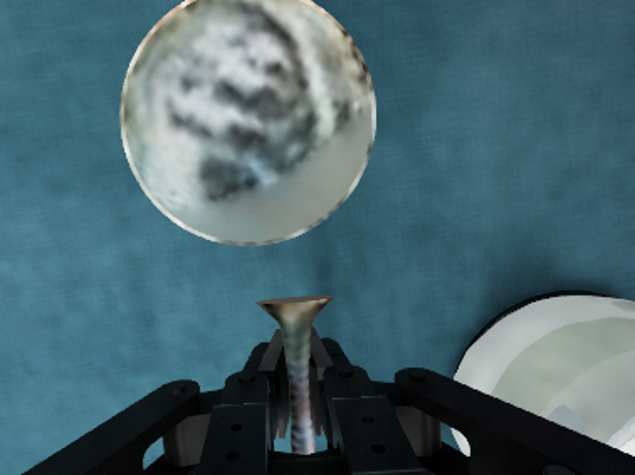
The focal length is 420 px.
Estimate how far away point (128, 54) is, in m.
0.226
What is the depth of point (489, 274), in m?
0.246
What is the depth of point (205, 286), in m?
0.251
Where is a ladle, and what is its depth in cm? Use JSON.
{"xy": [259, 66], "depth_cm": 13.8}
